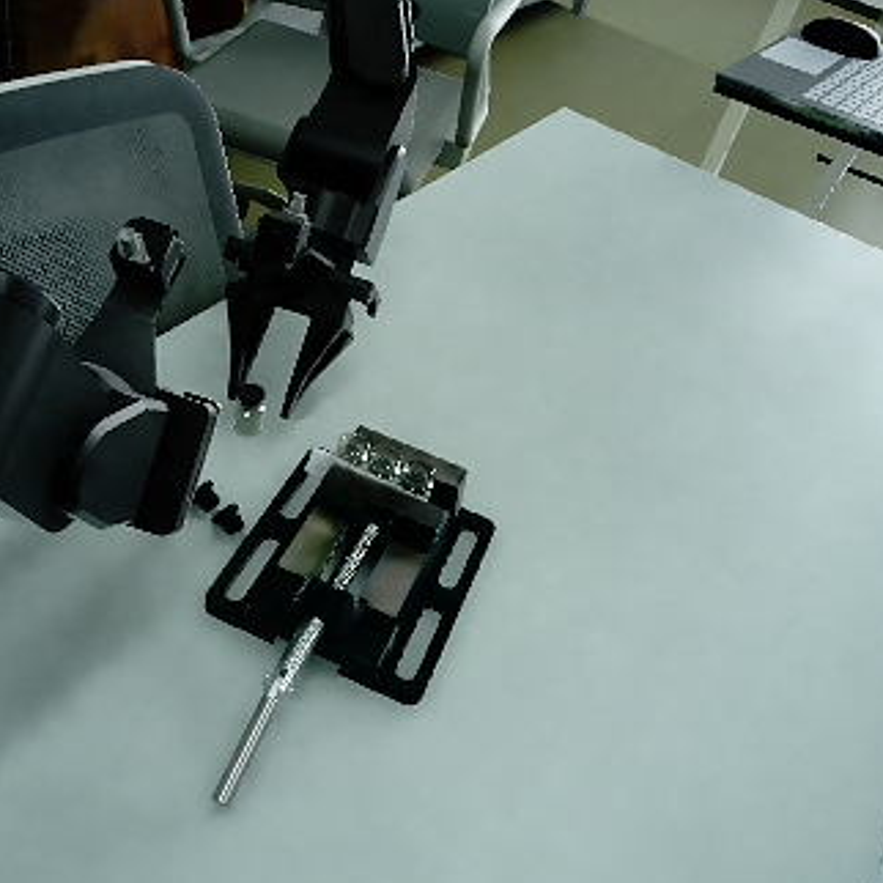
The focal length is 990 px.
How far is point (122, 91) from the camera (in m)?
0.700
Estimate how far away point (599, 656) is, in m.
0.593
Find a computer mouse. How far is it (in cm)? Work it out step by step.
Position in the image: (835, 37)
Edges: (806, 24), (880, 49)
Size in pixels = sqrt((880 - 806)**2 + (49 - 24)**2) = 78 px
Actual size ~ 8.9 cm
Depth = focal length * actual size / size in pixels = 990 * 8.9 / 78 = 113.0 cm
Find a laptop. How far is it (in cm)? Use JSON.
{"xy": [799, 78], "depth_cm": 109.9}
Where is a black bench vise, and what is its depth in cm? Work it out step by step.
Position in the image: (286, 599)
Edges: (214, 580), (433, 675)
Size in pixels = sqrt((433 - 214)**2 + (675 - 580)**2) = 239 px
Actual size ~ 13.7 cm
Depth = focal length * actual size / size in pixels = 990 * 13.7 / 239 = 56.7 cm
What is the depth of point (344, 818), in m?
0.490
